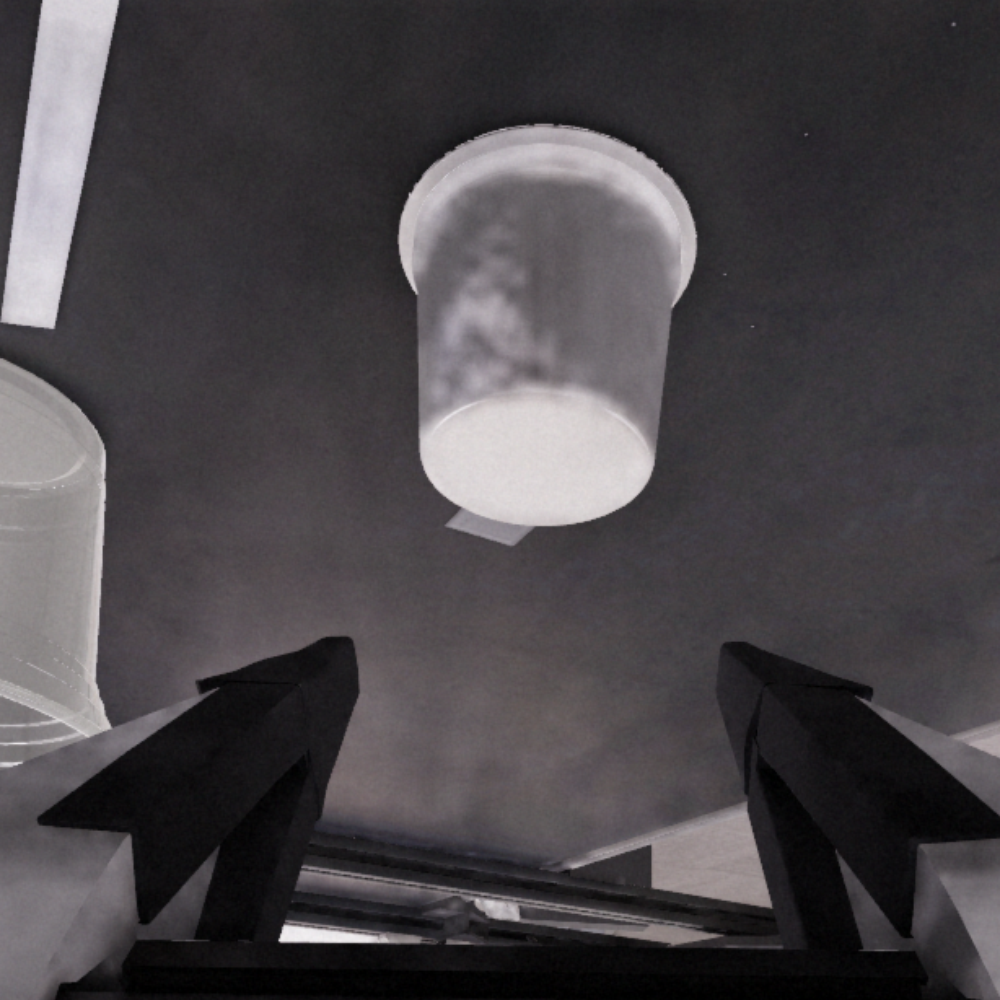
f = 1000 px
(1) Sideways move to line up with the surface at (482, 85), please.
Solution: left by 0.008 m
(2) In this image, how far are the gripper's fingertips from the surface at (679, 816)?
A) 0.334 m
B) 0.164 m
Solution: A
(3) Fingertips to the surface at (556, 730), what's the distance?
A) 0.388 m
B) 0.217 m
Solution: B
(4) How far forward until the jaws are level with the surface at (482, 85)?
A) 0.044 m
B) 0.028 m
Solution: B
